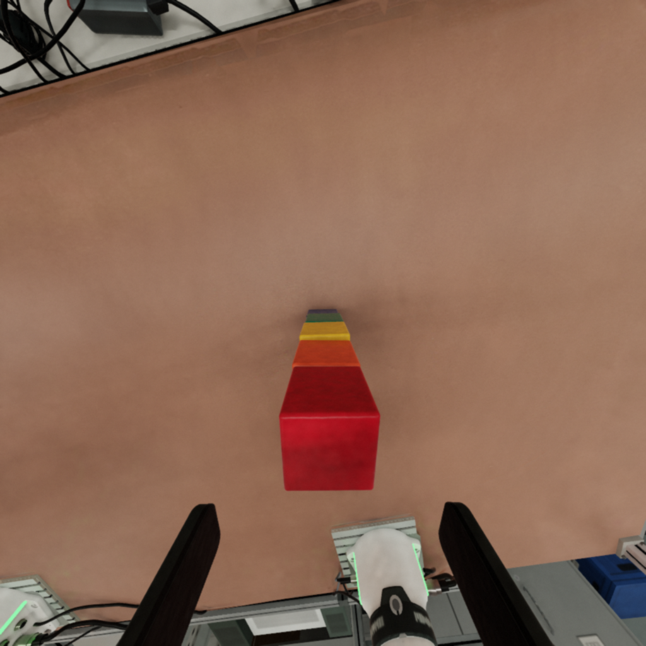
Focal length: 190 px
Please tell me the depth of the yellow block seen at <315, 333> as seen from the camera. approximately 19.2 centimeters
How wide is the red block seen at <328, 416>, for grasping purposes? approximately 4.7 centimeters
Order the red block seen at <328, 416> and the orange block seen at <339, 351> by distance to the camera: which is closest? the red block
